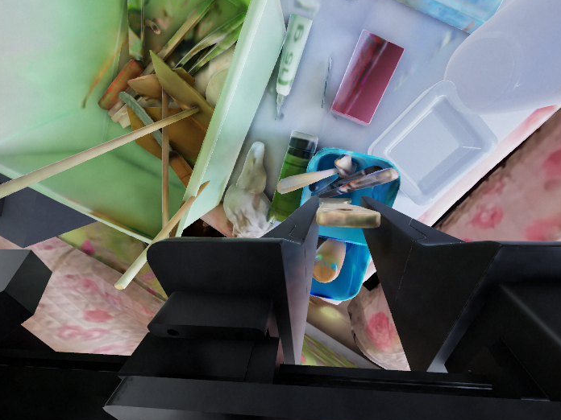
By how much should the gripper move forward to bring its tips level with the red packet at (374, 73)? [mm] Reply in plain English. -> Along the tool axis, the red packet at (374, 73) sits beyond the tool tip by 178 mm.
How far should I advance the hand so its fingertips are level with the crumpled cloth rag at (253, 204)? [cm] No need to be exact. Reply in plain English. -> In the gripper's forward direction, the gap from the tips to the crumpled cloth rag at (253, 204) measures 14 cm.
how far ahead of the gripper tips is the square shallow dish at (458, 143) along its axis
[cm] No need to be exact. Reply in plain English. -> Counting only the direction the gripper points, the square shallow dish at (458, 143) is ahead of the jaw tips by 18 cm.
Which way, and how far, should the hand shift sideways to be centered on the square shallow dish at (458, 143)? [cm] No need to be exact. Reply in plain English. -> The arm's lateral step to align the jaws with the square shallow dish at (458, 143) is 19 cm to the right.
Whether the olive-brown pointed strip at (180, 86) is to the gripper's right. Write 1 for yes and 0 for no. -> 0
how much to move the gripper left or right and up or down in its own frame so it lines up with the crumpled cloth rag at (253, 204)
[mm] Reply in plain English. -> To line the gripper up with the crumpled cloth rag at (253, 204) in its own frame, it should move 106 mm to the left and 82 mm down.
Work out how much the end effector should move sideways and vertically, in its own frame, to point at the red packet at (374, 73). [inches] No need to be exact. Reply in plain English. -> The sideways and vertical offset from the gripper's axis to the red packet at (374, 73) is 2 in to the right and 3 in up.
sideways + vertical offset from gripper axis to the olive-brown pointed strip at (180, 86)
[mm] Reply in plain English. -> The in-plane displacement from the gripper axis to the olive-brown pointed strip at (180, 86) amounts to 189 mm to the left and 73 mm up.
